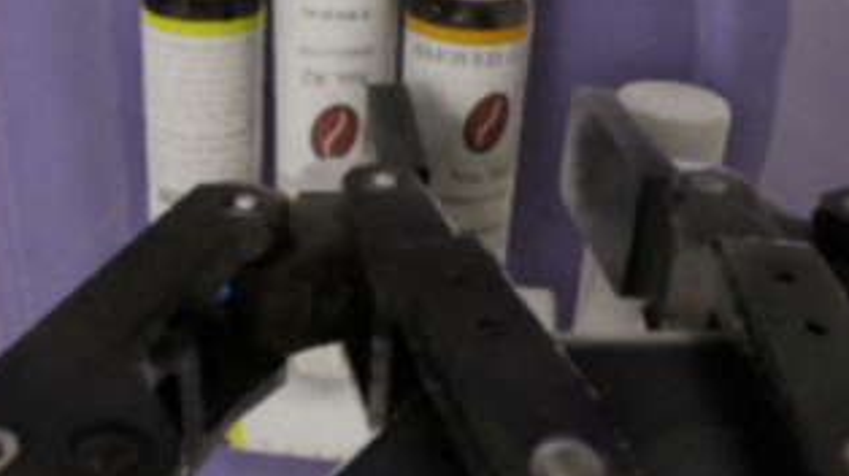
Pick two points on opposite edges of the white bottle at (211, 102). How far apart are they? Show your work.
Physical size ≈ 2.3 cm
Edges: (146, 102), (261, 102)
Size in pixels = 261 − 146 = 115 px
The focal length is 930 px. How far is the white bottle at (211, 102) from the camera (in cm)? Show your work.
Depth = focal length × physical size / size in pixels = 930 × 2.3 / 115 = 18.6 cm
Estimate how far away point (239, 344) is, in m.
0.122
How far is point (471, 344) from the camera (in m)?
0.085
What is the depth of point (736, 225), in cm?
11.6
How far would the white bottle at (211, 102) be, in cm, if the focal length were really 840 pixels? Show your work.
Depth = focal length × physical size / size in pixels = 840 × 2.3 / 115 = 16.8 cm
